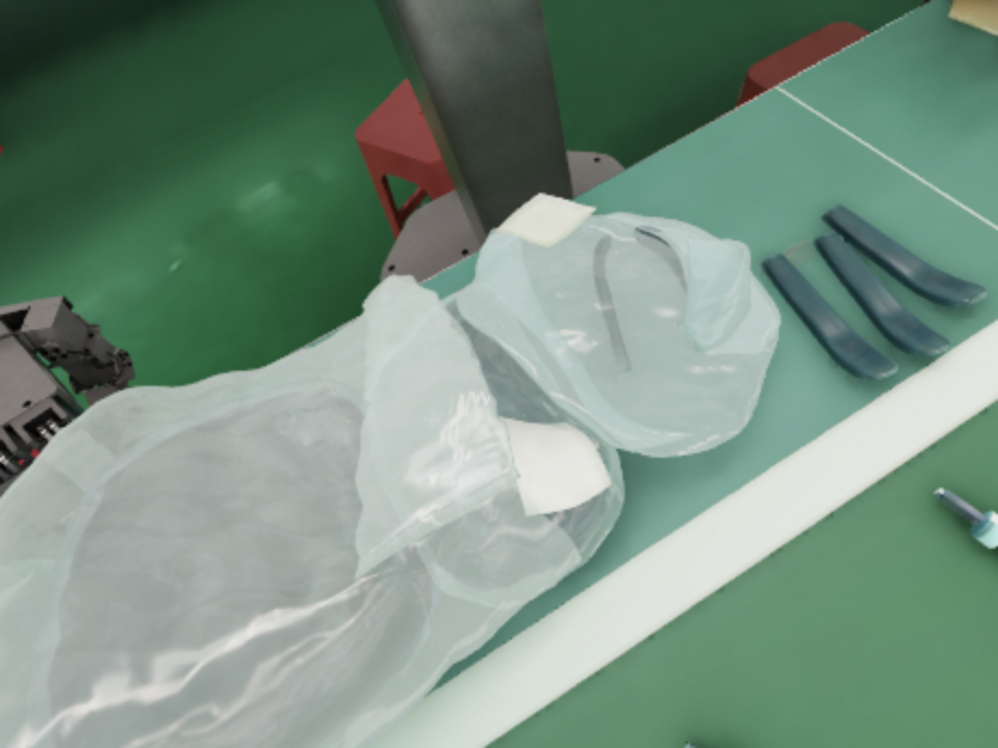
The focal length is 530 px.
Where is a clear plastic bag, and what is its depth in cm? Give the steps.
Location: (606, 304)
Opposite edges: (475, 271), (765, 376)
Span in the image = sqrt((765 - 475)^2 + (376 - 271)^2) = 308 px
Physical span: about 23.0 cm
Depth = focal length * physical span / span in the image = 530 * 23.0 / 308 = 39.6 cm
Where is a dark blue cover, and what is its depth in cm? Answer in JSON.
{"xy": [901, 269], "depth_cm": 41.2}
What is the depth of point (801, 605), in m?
0.33
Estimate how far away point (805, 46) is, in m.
1.06
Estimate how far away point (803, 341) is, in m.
0.41
